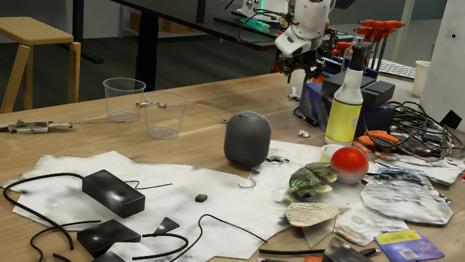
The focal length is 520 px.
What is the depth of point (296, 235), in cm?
85.9
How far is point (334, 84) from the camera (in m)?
1.331
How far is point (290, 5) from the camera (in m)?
1.361
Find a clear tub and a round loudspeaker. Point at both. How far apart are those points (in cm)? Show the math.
Clear tub: pixel (158, 125), depth ≈ 113.8 cm
Round loudspeaker: pixel (240, 149), depth ≈ 103.4 cm
Difference across the image ≈ 18.3 cm
Depth difference = 113.8 − 103.4 = 10.4 cm
Total distance = √(difference across the image² + depth difference²) = √(18.3² + 10.4²) = 21.0 cm
